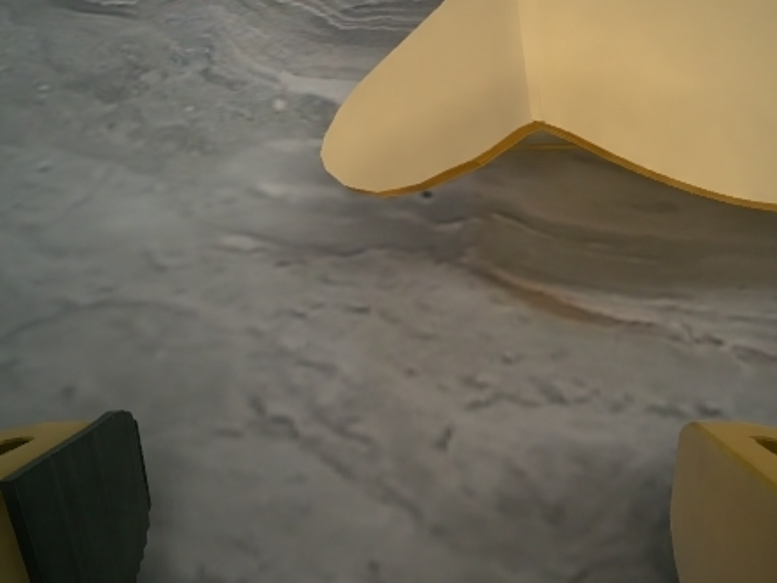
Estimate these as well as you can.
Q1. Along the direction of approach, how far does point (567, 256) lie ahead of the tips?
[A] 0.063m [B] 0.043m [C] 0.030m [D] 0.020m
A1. B

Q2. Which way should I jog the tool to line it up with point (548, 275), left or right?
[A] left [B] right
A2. B

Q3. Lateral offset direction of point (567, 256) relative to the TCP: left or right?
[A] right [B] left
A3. A

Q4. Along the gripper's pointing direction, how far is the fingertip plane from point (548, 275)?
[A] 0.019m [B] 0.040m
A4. B

